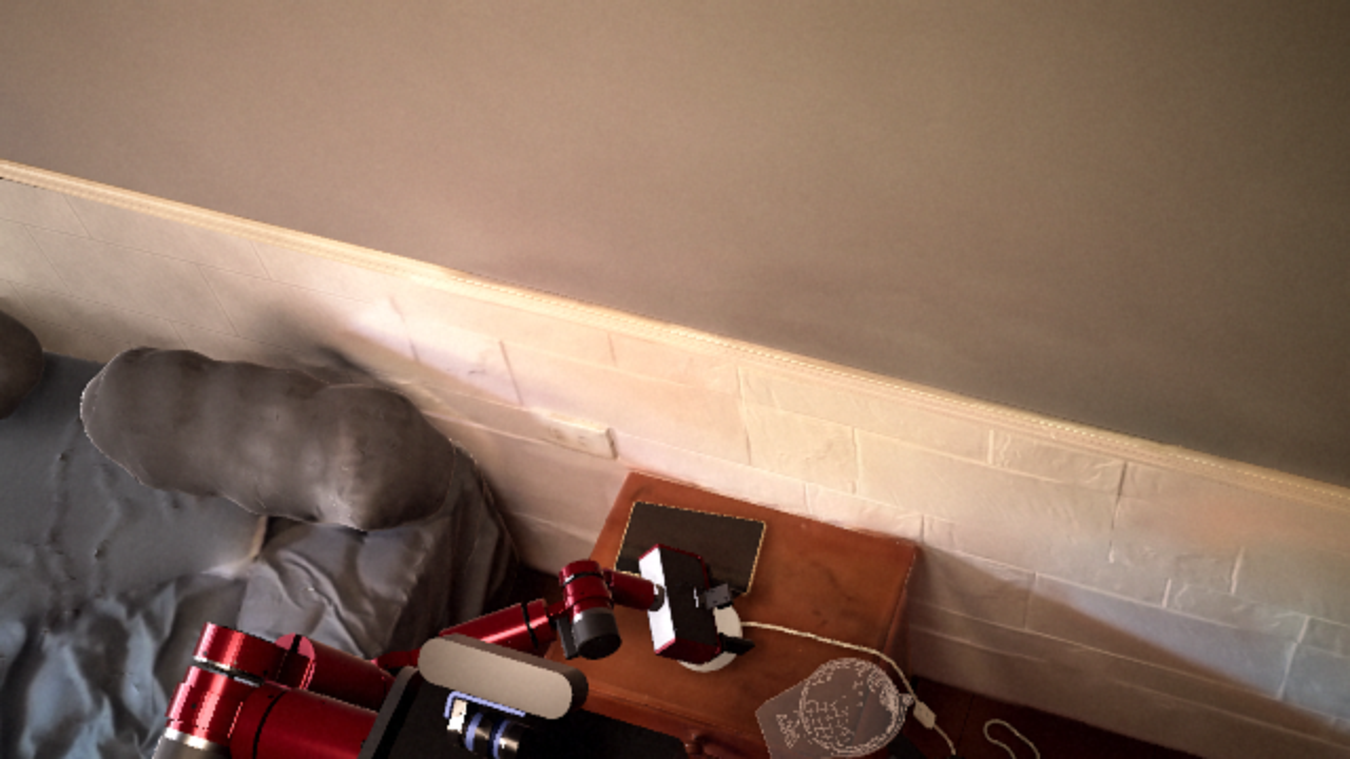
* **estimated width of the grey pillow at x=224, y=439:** 0.22 meters
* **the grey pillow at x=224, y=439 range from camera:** 2.58 meters
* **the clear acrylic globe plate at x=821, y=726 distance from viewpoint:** 2.36 meters
